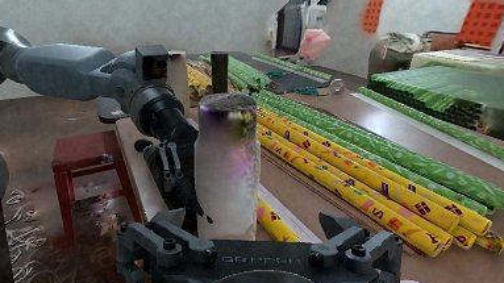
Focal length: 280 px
How far left/right must the TCP travel to sit in line with the yellow tube at x=391, y=192 (cm)?
right by 25.8 cm
What left-right shift would put the TCP in line with the white flask at x=220, y=179 (cm)?
left by 2.7 cm
Give the horizontal offset in the image from the fingertips to the surface at x=137, y=73. Give it in cm.
left by 15.6 cm
Which horizontal and vertical shift centers the end effector on the surface at x=140, y=119 (cm)?
left by 15.0 cm / up by 7.3 cm
wrist view, how much up or down to line the jaws with the white flask at x=220, y=179 (cm)?
up by 1.4 cm
Please find the distance between the surface at x=349, y=170 and the gripper's fingertips. Give it in cm.
39.8 cm
How far forward is the yellow tube at x=391, y=192, measured from the fingertips along where the gripper points (cm)?
26.7 cm
What is the depth gap between the gripper fingertips and the white flask at x=220, y=179, along the approach direction only (cm)?
3.9 cm
